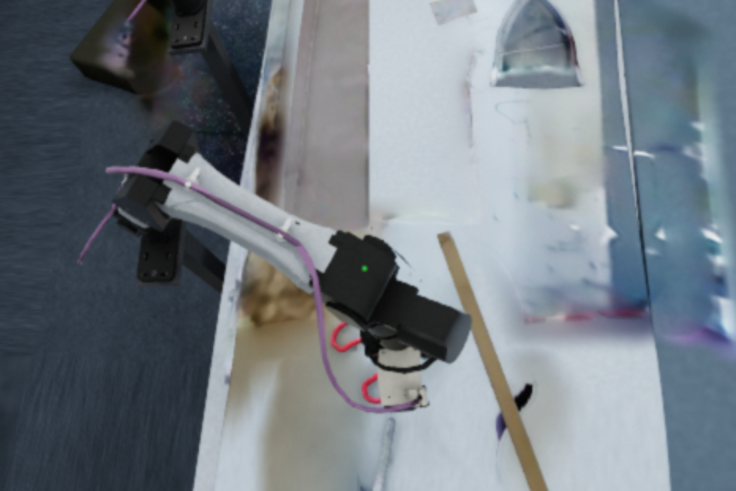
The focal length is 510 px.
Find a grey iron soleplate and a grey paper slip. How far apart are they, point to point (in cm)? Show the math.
Grey iron soleplate: at (525, 37), depth ≈ 90.9 cm
Grey paper slip: at (468, 5), depth ≈ 95.1 cm
Offset in the image plane ≈ 11.8 cm
Depth offset = 95.1 - 90.9 = 4.2 cm
Straight-line distance = √(offset in the image plane² + depth offset²) = √(11.8² + 4.2²) = 12.5 cm
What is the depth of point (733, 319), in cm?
72.6
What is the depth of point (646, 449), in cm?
69.9
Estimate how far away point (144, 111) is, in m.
2.044
